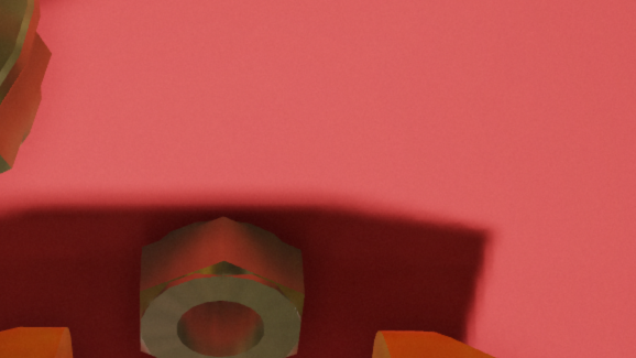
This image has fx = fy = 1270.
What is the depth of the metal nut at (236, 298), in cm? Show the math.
Actual span ≈ 1.3 cm
Endpoints: (140, 298), (303, 298)
Span in the image = 303 − 140 = 163 px
Depth = focal length × actual span ÷ span in the image = 1270 × 1.3 ÷ 163 = 10.1 cm
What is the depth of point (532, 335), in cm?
11.6
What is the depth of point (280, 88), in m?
0.095
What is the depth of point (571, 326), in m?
0.115
